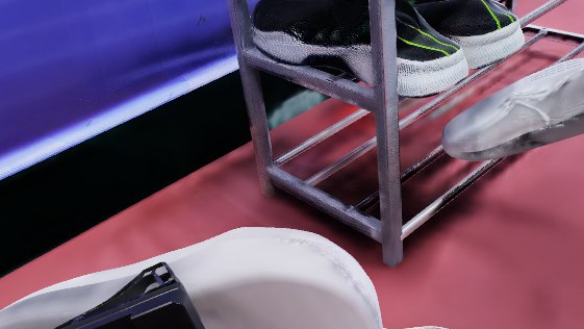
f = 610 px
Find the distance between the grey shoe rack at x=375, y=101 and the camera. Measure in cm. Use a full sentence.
Seen from the camera, the grey shoe rack at x=375, y=101 lies at a depth of 54.9 cm.

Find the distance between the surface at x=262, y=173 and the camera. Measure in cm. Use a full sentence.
Seen from the camera, the surface at x=262, y=173 lies at a depth of 76.6 cm.

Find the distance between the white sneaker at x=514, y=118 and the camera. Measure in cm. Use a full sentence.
Seen from the camera, the white sneaker at x=514, y=118 lies at a depth of 57.8 cm.

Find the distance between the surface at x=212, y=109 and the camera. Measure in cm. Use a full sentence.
Seen from the camera, the surface at x=212, y=109 lies at a depth of 83.7 cm.

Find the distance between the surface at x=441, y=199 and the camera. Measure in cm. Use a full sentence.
Seen from the camera, the surface at x=441, y=199 lies at a depth of 67.7 cm.

